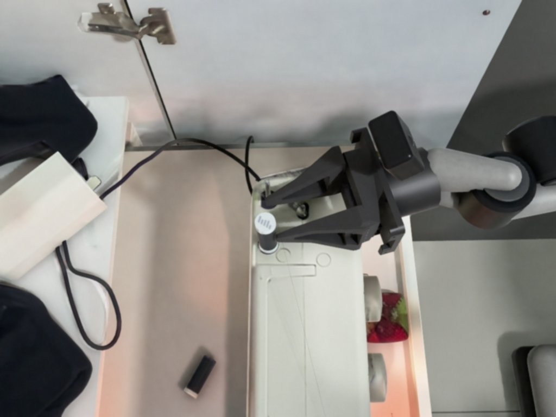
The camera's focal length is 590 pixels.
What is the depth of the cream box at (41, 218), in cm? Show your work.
Physical size ~ 9.4 cm
Endpoints: (14, 184), (61, 243)
Apparent size = sqrt((61 - 14)**2 + (243 - 184)**2) = 75 px
Distance = focal length * physical size / apparent size = 590 * 9.4 / 75 = 73.9 cm
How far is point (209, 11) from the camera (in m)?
0.68
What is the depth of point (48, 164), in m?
0.73
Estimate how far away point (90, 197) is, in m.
0.75
